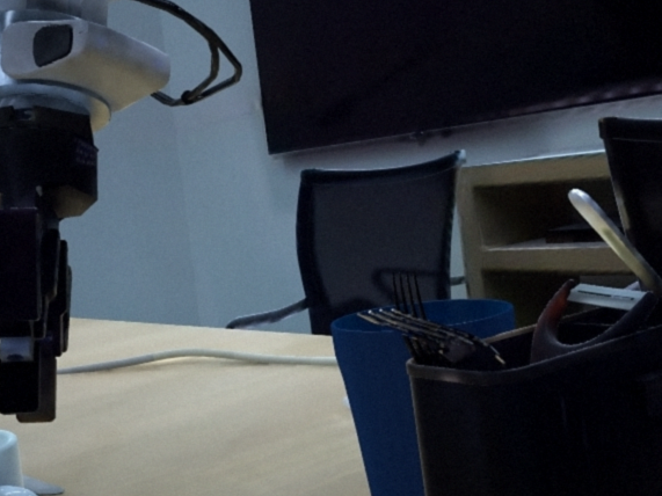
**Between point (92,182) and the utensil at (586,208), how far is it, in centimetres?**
28.6 centimetres.

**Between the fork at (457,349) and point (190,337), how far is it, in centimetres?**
97.0 centimetres.

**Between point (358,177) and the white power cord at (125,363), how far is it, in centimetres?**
109.0 centimetres.

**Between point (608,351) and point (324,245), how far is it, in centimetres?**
183.2 centimetres.

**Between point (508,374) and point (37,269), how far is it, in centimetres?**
27.3 centimetres.

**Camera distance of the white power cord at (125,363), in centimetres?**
113.0 centimetres.

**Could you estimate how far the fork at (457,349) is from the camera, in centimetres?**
37.2 centimetres.

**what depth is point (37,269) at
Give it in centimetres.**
52.8 centimetres.

